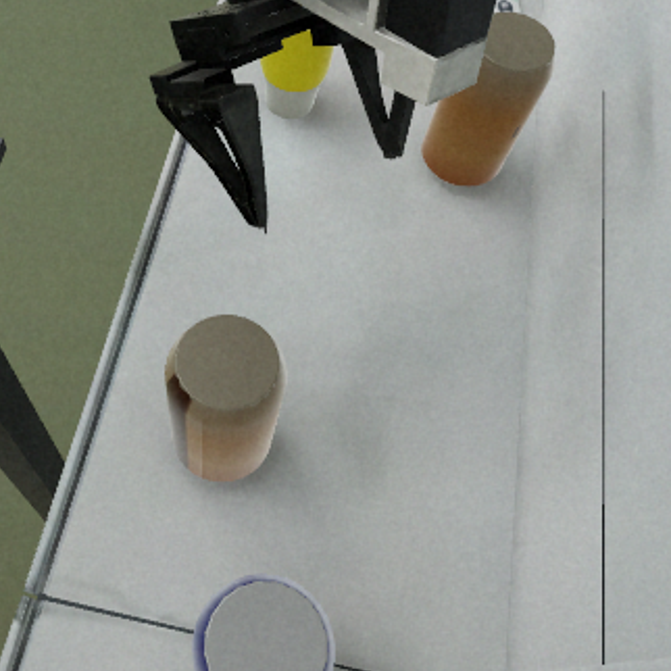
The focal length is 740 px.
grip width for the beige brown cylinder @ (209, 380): 6.0 centimeters
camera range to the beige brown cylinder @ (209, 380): 37.4 centimeters
